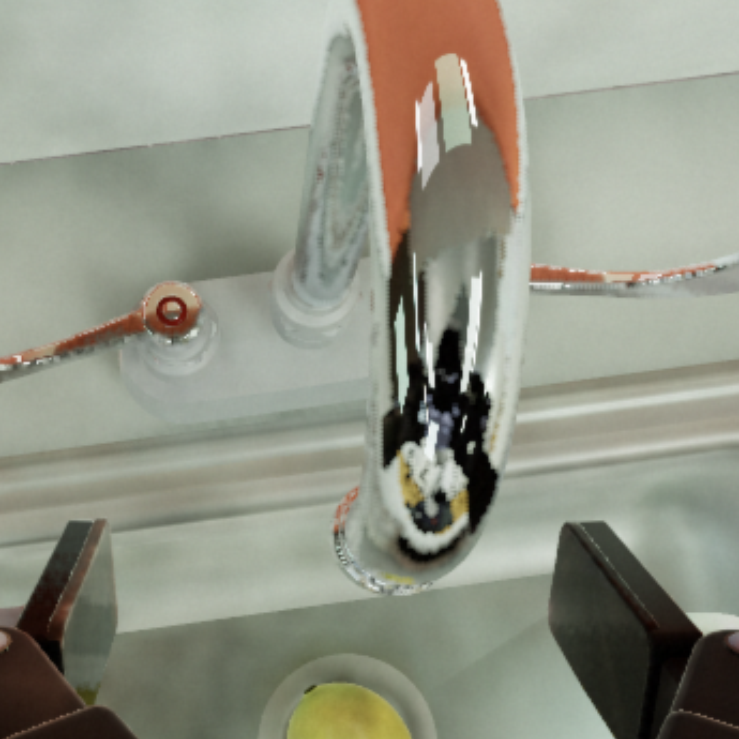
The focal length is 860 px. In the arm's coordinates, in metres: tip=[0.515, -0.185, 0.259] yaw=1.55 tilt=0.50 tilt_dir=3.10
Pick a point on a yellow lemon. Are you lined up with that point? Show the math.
Yellow lemon: pixel (348, 718)
Where the gripper would land: (282, 559)
Offset right in the image ≈ 0.029 m
Offset up in the image ≈ -0.072 m
Image right, in the arm's axes = (cos(yaw), sin(yaw)) = (cos(1.55), sin(1.55)) = (0.021, 1.000)
Image up, in the arm's axes = (-sin(yaw), cos(yaw)) = (-1.000, 0.021)
Move = offset right × image right + offset up × image up = 0.029 × (0.021, 1.000) + (-0.072) × (-1.000, 0.021) = (0.073, 0.027) m
New position = tip + move = (0.515, -0.185) + (0.073, 0.027) = (0.588, -0.158) m
Distance to move = √(0.073² + 0.027²) = 0.078 m
Lined up (within 0.02 m)? 0.078 ≥ 0.02, so no
